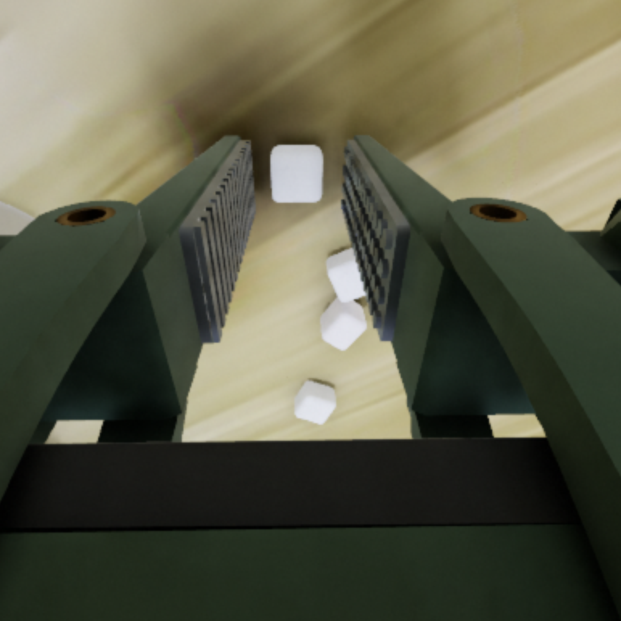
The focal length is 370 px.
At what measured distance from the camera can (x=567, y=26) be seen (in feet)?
0.341

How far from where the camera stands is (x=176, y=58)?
0.345 ft

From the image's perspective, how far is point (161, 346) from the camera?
0.047m

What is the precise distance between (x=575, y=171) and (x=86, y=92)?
0.528 ft

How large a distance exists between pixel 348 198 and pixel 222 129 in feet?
0.162

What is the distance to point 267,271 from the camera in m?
0.147

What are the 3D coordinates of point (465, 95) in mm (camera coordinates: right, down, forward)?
(47, -67, 113)

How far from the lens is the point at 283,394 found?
188 mm

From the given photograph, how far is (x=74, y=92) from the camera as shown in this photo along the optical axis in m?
0.109

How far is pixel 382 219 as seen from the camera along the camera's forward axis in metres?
0.060

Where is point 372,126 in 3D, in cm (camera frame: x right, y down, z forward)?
(1.9, -6.0, 11.7)

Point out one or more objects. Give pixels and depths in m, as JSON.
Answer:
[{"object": "white sugar cube", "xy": [298, 182], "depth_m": 0.114}]

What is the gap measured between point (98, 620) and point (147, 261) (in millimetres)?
34

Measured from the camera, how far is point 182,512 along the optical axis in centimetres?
2.0
